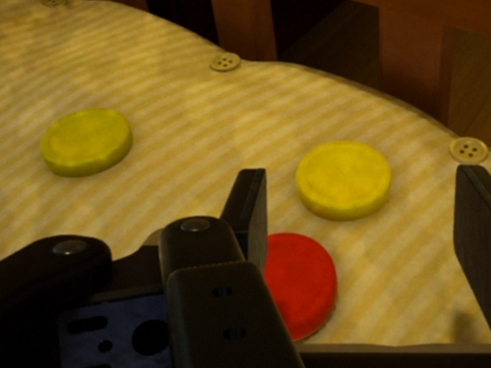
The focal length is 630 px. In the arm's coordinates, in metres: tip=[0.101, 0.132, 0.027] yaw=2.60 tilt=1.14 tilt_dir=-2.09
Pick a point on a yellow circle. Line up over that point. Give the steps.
Yellow circle: at (355, 181)
Going straight down, the gripper lands at: (363, 309)
Gap right in the image ≈ -0.001 m
Gap up in the image ≈ 0.044 m
Image right, in the arm's axes = (cos(yaw), sin(yaw)) = (cos(2.60), sin(2.60)) = (-0.857, 0.516)
Image up, in the arm's axes = (-sin(yaw), cos(yaw)) = (-0.516, -0.857)
Move = gap right × image right + gap up × image up = -0.001 × (-0.857, 0.516) + 0.044 × (-0.516, -0.857) = (-0.022, -0.038) m
Target = tip + move = (0.101, 0.132) + (-0.022, -0.038) = (0.079, 0.094) m
Distance to move = √((-0.022)² + (-0.038)²) = 0.044 m
Already lined up (within 0.02 m)? 0.044 ≥ 0.02, so no
